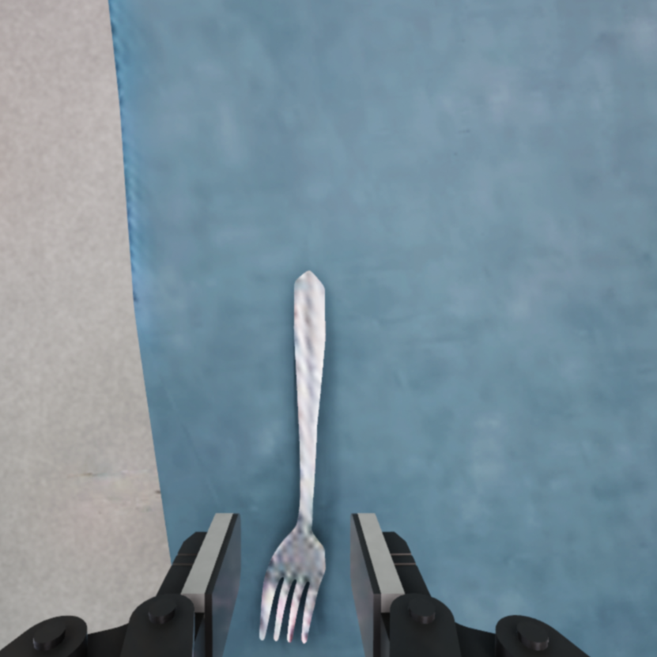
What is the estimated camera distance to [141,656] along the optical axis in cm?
7.4

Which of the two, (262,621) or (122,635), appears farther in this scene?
(262,621)

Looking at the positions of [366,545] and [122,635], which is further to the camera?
[366,545]

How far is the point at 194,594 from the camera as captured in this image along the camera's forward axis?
0.09 m

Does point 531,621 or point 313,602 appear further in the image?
point 313,602

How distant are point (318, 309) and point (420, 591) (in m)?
0.13

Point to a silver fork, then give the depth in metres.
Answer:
[303, 566], 0.213 metres

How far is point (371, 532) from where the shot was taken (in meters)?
0.12

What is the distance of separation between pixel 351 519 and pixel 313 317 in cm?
9.7

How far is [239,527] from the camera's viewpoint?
128 millimetres

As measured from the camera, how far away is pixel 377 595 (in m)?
0.09

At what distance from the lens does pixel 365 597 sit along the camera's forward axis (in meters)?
0.10

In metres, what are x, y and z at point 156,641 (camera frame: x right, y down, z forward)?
(-0.031, 0.056, 0.077)

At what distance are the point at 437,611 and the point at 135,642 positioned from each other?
5.6 centimetres

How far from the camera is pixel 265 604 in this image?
211 millimetres

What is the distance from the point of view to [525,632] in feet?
0.27

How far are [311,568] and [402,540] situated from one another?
11.2 cm

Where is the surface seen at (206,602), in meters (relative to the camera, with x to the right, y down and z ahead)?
(-0.026, 0.058, 0.092)
